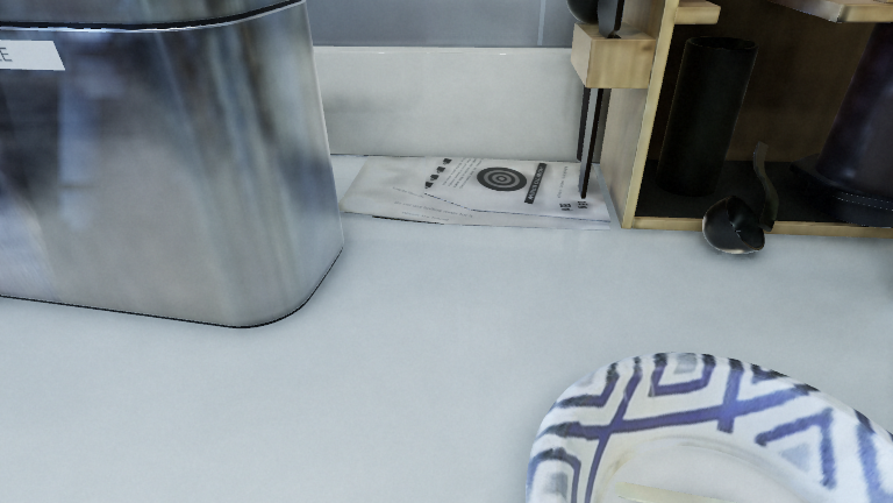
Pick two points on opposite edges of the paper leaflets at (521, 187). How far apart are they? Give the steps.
Physical size ≈ 15.4 cm
Edges: (425, 182), (602, 192)
Size in the image = √((602 - 425)² + (192 - 182)²) = 177 px
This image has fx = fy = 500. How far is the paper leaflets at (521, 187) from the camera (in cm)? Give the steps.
Distance = focal length × physical size / size in the image = 500 × 15.4 / 177 = 43.5 cm
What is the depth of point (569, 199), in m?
0.417
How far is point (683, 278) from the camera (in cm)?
32.8
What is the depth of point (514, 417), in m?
0.239
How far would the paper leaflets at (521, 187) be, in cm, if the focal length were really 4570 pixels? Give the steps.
Distance = focal length × physical size / size in the image = 4570 × 15.4 / 177 = 397.6 cm
